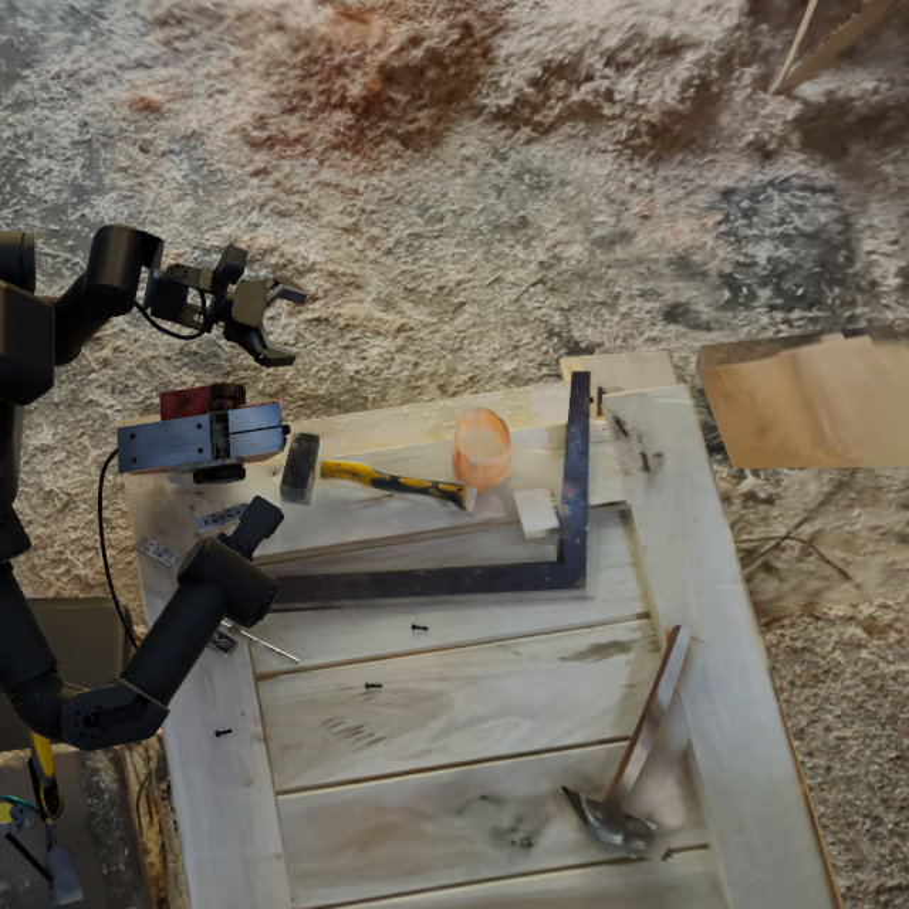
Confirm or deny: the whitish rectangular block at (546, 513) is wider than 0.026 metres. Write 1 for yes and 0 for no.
1
